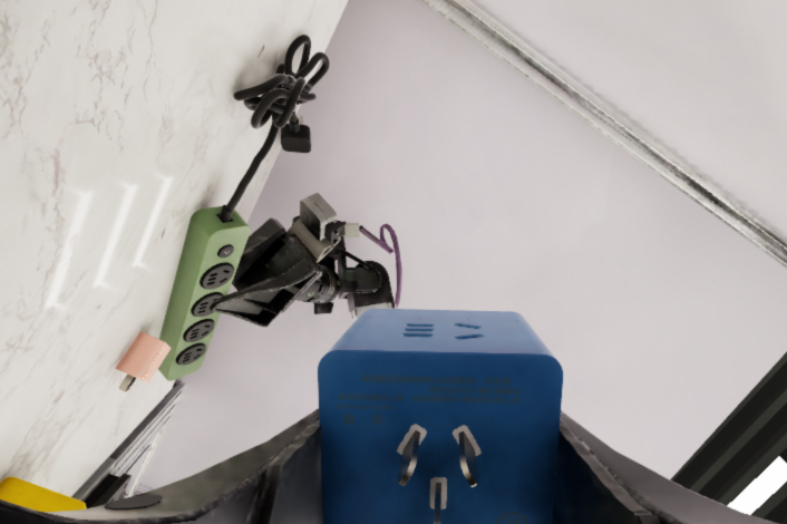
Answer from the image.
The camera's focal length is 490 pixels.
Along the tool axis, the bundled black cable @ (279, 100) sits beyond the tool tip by 15.0 in.
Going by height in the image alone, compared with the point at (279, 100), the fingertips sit lower.
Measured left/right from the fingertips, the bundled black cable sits 6.2 in to the left.
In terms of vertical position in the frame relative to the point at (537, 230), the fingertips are further down.
